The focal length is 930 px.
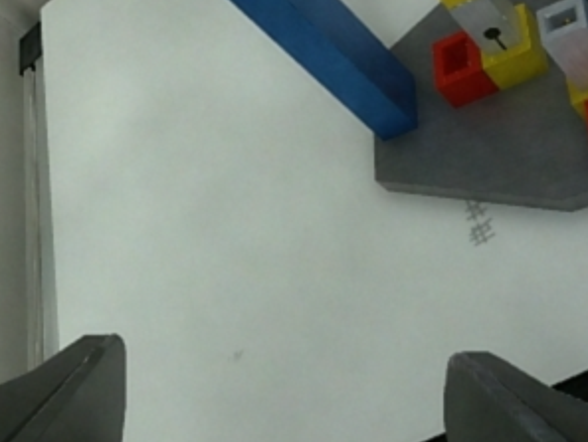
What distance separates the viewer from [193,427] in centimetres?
57.0

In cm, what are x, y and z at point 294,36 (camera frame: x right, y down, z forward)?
(0.0, -9.6, 48.3)

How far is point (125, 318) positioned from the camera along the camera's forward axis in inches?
25.87

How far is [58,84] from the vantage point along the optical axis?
0.884 metres

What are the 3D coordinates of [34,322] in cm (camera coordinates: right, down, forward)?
(-21.0, 8.1, 75.6)

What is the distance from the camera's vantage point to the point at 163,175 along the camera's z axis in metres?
0.708

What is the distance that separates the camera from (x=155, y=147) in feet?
2.401

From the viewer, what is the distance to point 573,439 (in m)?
0.108

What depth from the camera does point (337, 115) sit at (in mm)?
617

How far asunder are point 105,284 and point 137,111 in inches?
6.34

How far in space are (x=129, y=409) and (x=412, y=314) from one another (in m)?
0.212

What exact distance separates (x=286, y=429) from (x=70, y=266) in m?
0.276

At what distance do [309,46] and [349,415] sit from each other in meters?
0.196

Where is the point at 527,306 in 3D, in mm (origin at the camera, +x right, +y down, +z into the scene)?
(114, 41, 468)

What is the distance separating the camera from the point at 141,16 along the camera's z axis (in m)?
0.844

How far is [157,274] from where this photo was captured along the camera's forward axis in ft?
2.157
